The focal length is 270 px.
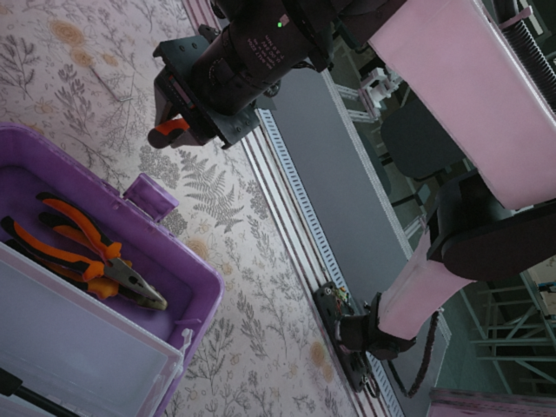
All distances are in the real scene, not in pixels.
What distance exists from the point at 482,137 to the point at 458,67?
56mm

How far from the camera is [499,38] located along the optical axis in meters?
0.159

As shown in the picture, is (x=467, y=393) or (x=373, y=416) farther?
(x=467, y=393)

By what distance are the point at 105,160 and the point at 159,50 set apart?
7.66 inches

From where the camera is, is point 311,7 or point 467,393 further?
point 467,393

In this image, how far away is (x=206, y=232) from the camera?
1.368ft

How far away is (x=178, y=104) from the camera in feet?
0.806

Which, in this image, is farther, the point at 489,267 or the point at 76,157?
the point at 76,157

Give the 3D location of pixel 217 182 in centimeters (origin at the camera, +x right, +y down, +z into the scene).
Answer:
(-10.5, -4.6, 46.7)

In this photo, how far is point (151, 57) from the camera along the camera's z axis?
46.4 cm

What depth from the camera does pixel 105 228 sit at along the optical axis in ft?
1.056

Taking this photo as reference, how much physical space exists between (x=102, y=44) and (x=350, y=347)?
2.145 feet

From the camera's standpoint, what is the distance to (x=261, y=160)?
1.852 ft

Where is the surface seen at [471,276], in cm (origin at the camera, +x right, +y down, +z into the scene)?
(18.7, 6.6, 25.9)

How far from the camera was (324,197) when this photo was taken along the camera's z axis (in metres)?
0.678

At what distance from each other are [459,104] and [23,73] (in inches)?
18.24

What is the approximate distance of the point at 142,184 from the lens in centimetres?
28.8
